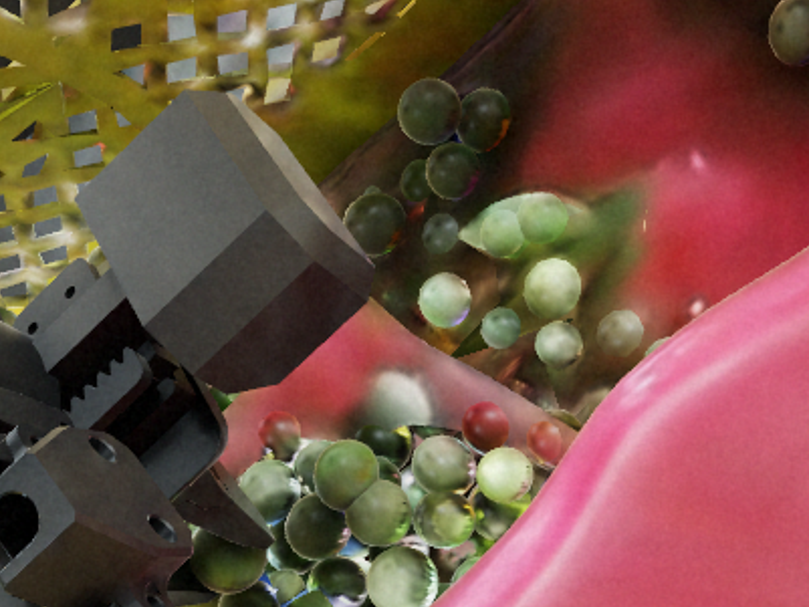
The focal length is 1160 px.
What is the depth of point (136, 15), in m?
0.32
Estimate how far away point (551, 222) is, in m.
0.37
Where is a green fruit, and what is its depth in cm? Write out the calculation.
Location: (350, 460)
Endpoints: (319, 494), (369, 447)
Size in pixels = sqrt((369 - 319)^2 + (494 - 447)^2) = 69 px
Actual size: about 2.0 cm
Distance from the camera = focal length * actual size / size in pixels = 1160 * 2.0 / 69 = 33.6 cm
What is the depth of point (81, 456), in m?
0.19
